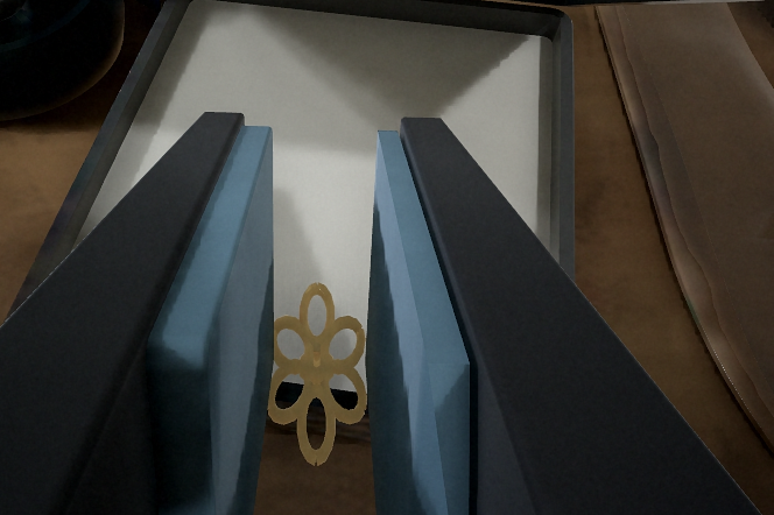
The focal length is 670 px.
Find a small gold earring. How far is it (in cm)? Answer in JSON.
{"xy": [310, 365], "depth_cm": 7.5}
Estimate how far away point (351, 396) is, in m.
0.089
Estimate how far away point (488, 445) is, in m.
0.029
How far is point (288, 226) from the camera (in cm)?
10.9
